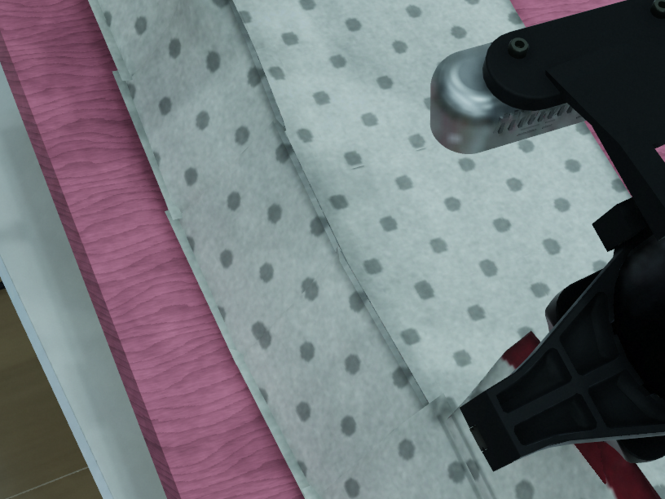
What is the distance between the camera and pixel (579, 40)? Tell me briefly.
=> Approximately 39.2 cm.
distance camera pixel (628, 355)
Tell me briefly.
=> The depth is 39.9 cm.
Checking: how far is pixel (657, 280) from my camera right now? Tell me briefly.
=> Its depth is about 38.2 cm.
Please determine whether pixel (409, 445) is closer to the camera than pixel (551, 418). True or false?
=> false
am i right that pixel (236, 105) is further from camera than pixel (568, 136)
True or false?
=> false
distance pixel (579, 40) and pixel (551, 418)
Tell me briefly.
=> Roughly 10.2 cm.
